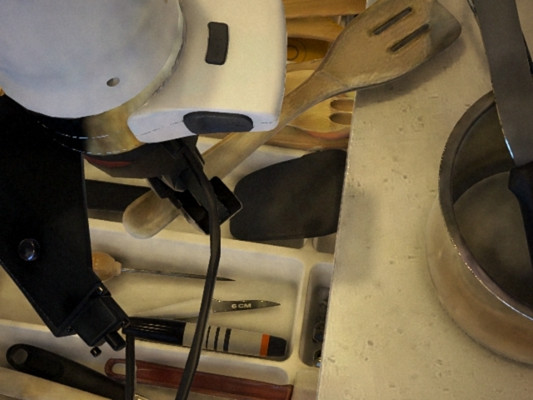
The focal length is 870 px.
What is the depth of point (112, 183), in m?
0.785
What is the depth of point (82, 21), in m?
0.309
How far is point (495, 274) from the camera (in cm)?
59.6
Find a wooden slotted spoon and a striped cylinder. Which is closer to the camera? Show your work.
Wooden slotted spoon: pixel (370, 60), depth ≈ 63.9 cm
Striped cylinder: pixel (227, 335), depth ≈ 72.4 cm
Comparison: 63.9 < 72.4
Answer: wooden slotted spoon
